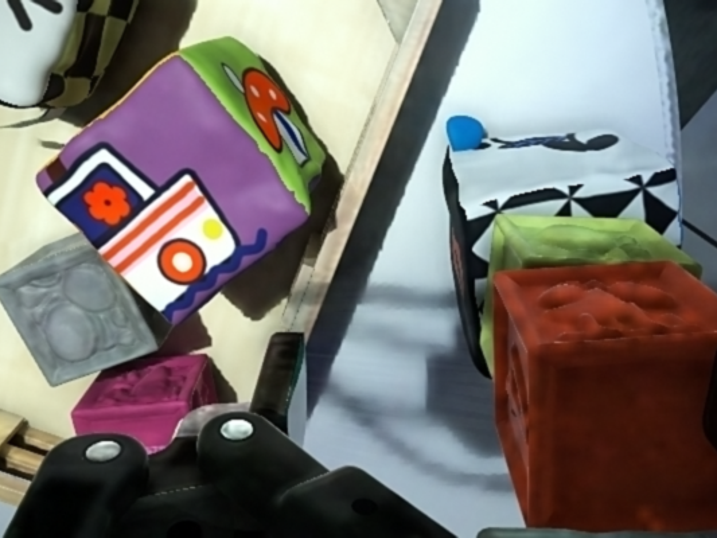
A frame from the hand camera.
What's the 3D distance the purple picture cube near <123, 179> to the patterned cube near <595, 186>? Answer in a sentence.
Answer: I'd say 0.172 m.
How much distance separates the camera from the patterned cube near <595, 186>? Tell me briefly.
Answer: 0.270 m.
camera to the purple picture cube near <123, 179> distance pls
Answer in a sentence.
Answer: The depth is 0.270 m.
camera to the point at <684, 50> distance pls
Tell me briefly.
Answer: Estimated at 1.341 m.
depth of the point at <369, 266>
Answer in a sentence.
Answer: I'd say 0.368 m.
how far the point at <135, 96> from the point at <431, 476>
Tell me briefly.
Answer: Around 0.257 m, point to point.
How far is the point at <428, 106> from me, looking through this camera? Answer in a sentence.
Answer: It's roughly 0.342 m from the lens.
